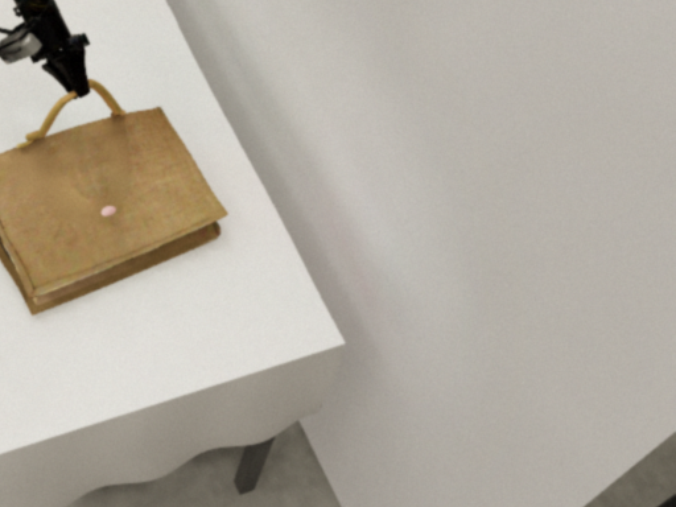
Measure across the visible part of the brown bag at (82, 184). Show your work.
Real size ≈ 30.9 cm
Edge pixels: (44, 119), (135, 274)
Size in the image = √((135 - 44)² + (274 - 119)²) = 180 px
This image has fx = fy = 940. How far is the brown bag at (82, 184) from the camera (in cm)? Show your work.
Distance = focal length · real size / size in the image = 940 · 30.9 / 180 = 161.4 cm
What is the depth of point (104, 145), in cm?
165.4
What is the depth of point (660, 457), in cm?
245.6
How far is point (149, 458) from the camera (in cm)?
163.1
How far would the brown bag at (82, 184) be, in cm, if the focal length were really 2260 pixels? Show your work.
Distance = focal length · real size / size in the image = 2260 · 30.9 / 180 = 388.0 cm
